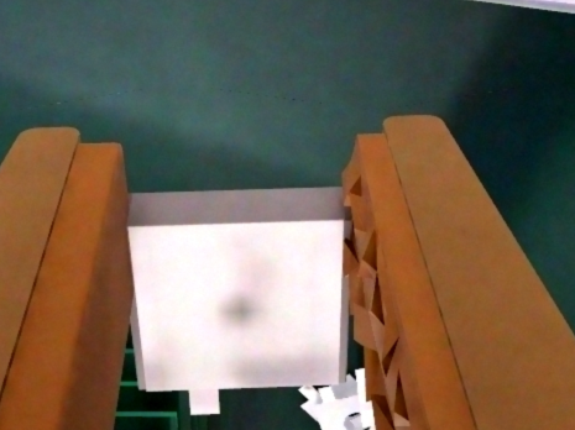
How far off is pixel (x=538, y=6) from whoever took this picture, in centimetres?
About 12.0 cm
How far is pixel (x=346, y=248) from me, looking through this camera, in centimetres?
About 6.7 cm
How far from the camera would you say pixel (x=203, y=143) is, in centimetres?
About 17.5 cm
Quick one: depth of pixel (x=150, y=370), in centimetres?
About 7.3 cm
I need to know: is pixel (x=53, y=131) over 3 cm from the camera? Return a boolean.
True
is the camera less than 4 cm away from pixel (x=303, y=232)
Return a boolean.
False
